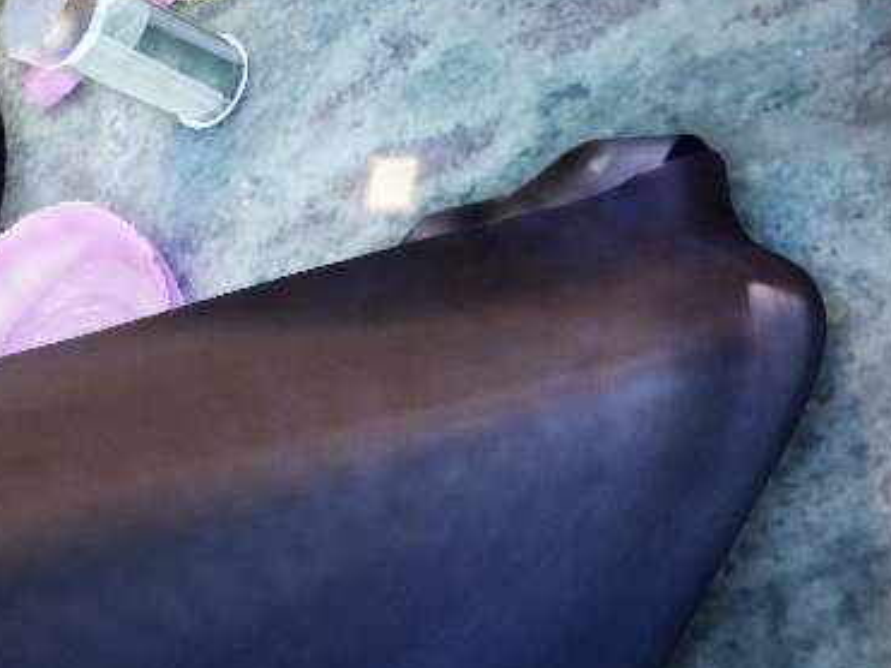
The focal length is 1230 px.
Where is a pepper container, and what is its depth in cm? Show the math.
Position in the image: (202, 80)
Edge pixels: (137, 105), (178, 7)
Apparent size = √((178 − 137)² + (105 − 7)²) = 106 px
True size ≈ 4.4 cm
Depth = focal length × true size ÷ apparent size = 1230 × 4.4 ÷ 106 = 51.1 cm
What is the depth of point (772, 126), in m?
0.377
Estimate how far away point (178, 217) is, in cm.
52.7
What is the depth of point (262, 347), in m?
0.217
